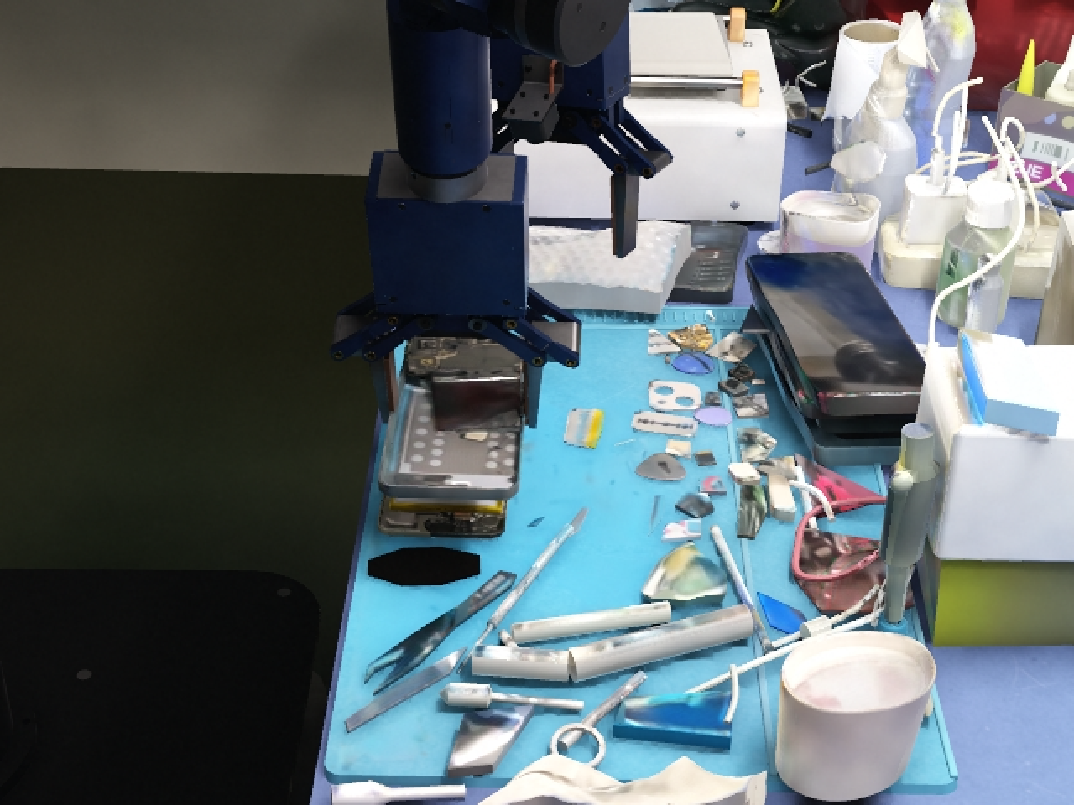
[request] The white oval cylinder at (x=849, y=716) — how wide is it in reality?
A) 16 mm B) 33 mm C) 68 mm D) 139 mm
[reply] C
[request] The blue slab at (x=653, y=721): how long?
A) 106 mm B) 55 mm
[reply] B
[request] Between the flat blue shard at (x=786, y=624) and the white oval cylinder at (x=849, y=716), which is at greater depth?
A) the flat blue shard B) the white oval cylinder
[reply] A
